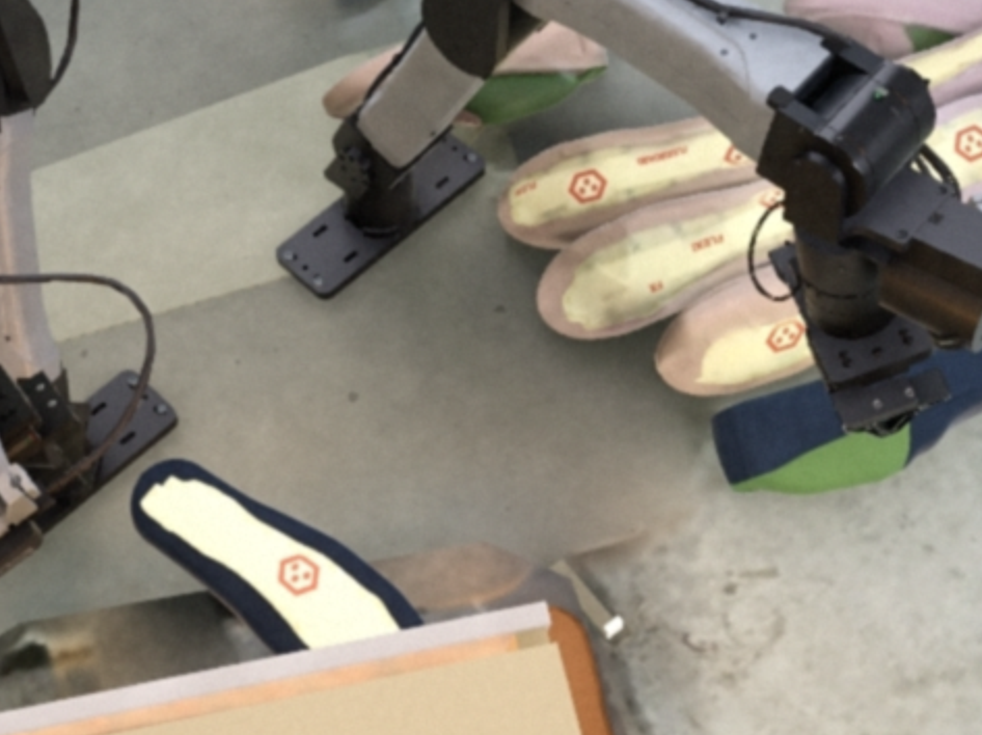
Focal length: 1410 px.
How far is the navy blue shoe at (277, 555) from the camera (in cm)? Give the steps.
Real size ~ 7.7 cm
Edge pixels: (232, 610), (304, 523)
Size in pixels = sqrt((304 - 232)**2 + (610 - 523)**2) = 113 px
Distance = focal length * real size / size in pixels = 1410 * 7.7 / 113 = 96.1 cm
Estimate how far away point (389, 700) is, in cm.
50.1
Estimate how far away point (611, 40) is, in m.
0.808
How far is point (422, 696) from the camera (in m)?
0.501
